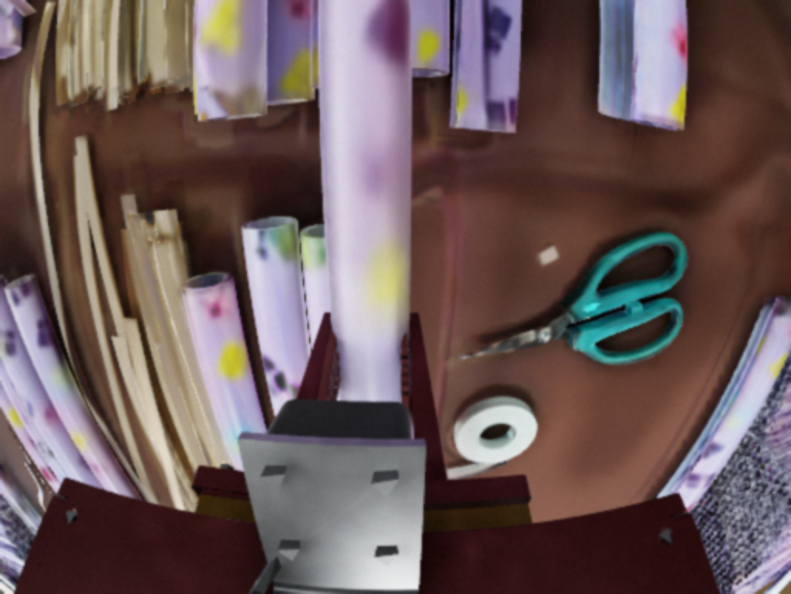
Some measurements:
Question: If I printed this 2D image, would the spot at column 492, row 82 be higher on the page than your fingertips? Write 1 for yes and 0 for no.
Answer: 1

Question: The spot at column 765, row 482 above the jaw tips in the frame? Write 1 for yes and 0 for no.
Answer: 0

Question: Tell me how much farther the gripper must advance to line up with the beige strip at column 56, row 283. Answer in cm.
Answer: 5.2

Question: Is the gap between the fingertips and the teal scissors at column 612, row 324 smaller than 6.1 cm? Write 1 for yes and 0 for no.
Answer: 0

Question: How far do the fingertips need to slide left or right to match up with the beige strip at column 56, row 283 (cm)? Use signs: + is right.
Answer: -22.8

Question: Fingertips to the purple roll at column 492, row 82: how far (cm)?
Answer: 11.3

